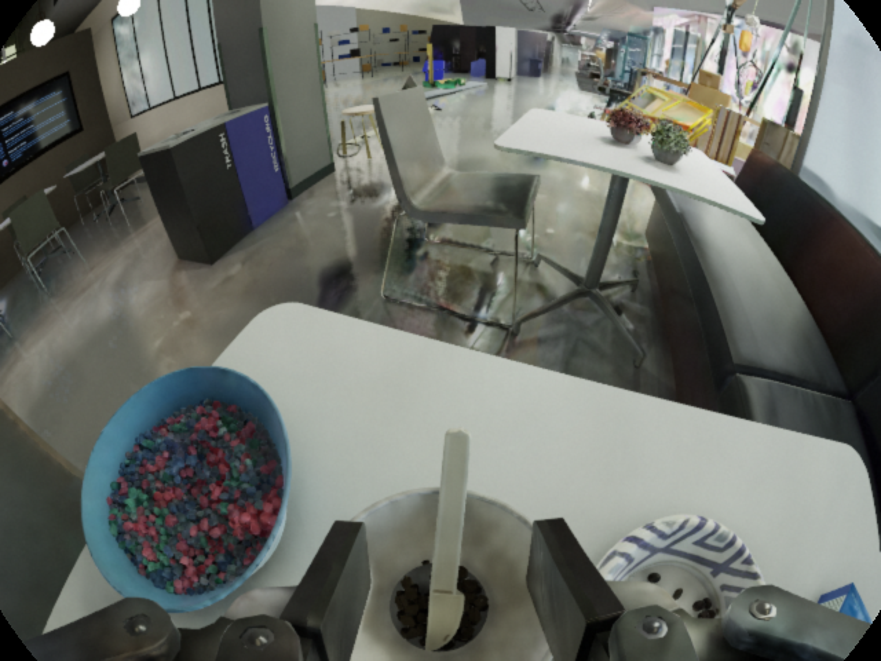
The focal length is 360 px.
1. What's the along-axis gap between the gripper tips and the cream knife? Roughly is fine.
about 2 in
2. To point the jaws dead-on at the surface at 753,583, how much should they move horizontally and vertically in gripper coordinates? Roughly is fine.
right by 8 in, then down by 4 in
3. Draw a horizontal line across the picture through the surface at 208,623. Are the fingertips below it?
no
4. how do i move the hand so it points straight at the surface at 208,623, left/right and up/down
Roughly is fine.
left by 6 in, then down by 6 in
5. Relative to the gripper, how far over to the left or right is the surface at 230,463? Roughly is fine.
left by 6 in
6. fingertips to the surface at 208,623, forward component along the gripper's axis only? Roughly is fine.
about 3 in
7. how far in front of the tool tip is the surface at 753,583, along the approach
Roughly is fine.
about 2 in
